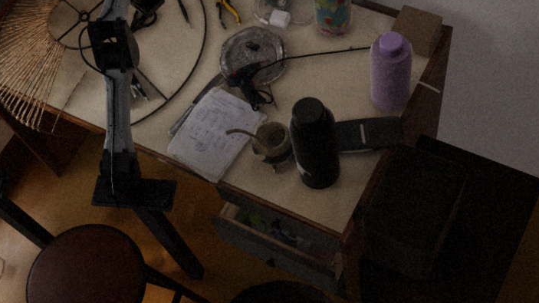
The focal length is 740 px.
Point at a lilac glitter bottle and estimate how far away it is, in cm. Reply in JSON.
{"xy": [393, 70], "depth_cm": 165.1}
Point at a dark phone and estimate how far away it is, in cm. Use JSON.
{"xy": [366, 138], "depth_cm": 178.9}
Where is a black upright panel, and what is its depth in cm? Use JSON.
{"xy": [402, 242], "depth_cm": 167.1}
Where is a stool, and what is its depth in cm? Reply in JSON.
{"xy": [69, 295], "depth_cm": 206.9}
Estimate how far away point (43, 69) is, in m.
1.972
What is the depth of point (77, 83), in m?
2.020
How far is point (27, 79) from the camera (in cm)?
200.5
